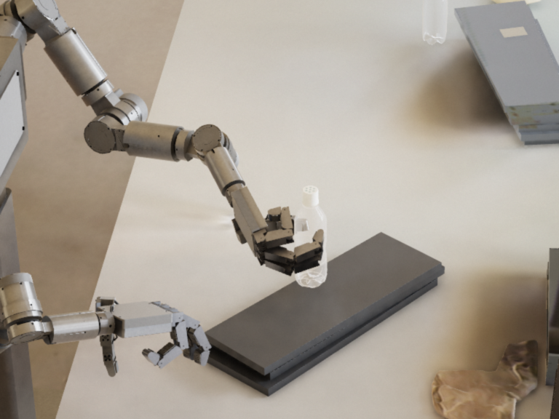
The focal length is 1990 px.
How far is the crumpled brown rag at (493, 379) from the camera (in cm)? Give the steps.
Actual size ≈ 19.2 cm
Opposite edges: (433, 379), (536, 379)
Apparent size = 536 − 433 = 103 px
Depth = focal length × actual size / apparent size = 1990 × 19.2 / 103 = 371.0 cm
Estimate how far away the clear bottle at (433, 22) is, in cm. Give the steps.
Actual size ≈ 6.0 cm
Opposite edges: (422, 22), (446, 22)
Apparent size = 446 − 422 = 24 px
Depth = focal length × actual size / apparent size = 1990 × 6.0 / 24 = 497.5 cm
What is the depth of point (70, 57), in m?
4.042
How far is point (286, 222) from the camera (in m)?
3.763
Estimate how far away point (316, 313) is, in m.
3.832
